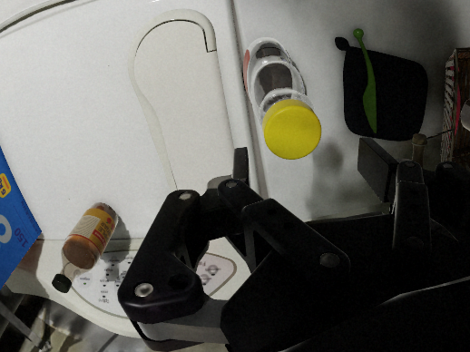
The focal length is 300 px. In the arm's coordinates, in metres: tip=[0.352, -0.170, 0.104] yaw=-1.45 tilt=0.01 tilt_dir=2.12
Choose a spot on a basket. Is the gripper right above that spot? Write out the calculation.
Basket: pixel (466, 56)
Spot straight below the gripper: (295, 135)
Error right in the image ≈ 0.337 m
Error up in the image ≈ 0.027 m
Image right, in the arm's axes = (cos(yaw), sin(yaw)) = (cos(-1.45), sin(-1.45)) = (0.121, -0.993)
Image up, in the arm's axes = (-sin(yaw), cos(yaw)) = (0.993, 0.121)
Move = error right * image right + error up * image up = 0.337 * (0.121, -0.993) + 0.027 * (0.993, 0.121) = (0.068, -0.331) m
Goal = tip + move = (0.352, -0.170) + (0.068, -0.331) = (0.420, -0.501) m
Length of the move = sqrt(0.068^2 + (-0.331)^2) = 0.338 m
Lined up (within 0.02 m)? 0.338 >= 0.02, so no
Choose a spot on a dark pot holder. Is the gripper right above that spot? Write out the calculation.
Dark pot holder: pixel (406, 107)
Spot straight below the gripper: (295, 135)
Error right in the image ≈ 0.226 m
Error up in the image ≈ -0.062 m (measured parallel to the ground, though from here the point appears above the landing spot)
Image right, in the arm's axes = (cos(yaw), sin(yaw)) = (cos(-1.45), sin(-1.45)) = (0.121, -0.993)
Image up, in the arm's axes = (-sin(yaw), cos(yaw)) = (0.993, 0.121)
Move = error right * image right + error up * image up = 0.226 * (0.121, -0.993) + (-0.062) * (0.993, 0.121) = (-0.034, -0.232) m
Goal = tip + move = (0.352, -0.170) + (-0.034, -0.232) = (0.318, -0.402) m
Length of the move = sqrt((-0.034)^2 + (-0.232)^2) = 0.234 m
Lined up (within 0.02 m)? 0.234 >= 0.02, so no
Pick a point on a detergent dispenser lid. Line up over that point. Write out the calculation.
Detergent dispenser lid: pixel (171, 53)
Spot straight below the gripper: (295, 135)
Error right in the image ≈ -0.130 m
Error up in the image ≈ 0.041 m
Image right, in the arm's axes = (cos(yaw), sin(yaw)) = (cos(-1.45), sin(-1.45)) = (0.121, -0.993)
Image up, in the arm's axes = (-sin(yaw), cos(yaw)) = (0.993, 0.121)
Move = error right * image right + error up * image up = -0.130 * (0.121, -0.993) + 0.041 * (0.993, 0.121) = (0.025, 0.134) m
Goal = tip + move = (0.352, -0.170) + (0.025, 0.134) = (0.377, -0.036) m
Length of the move = sqrt(0.025^2 + 0.134^2) = 0.136 m
Already lined up (within 0.02 m)? 0.136 >= 0.02, so no
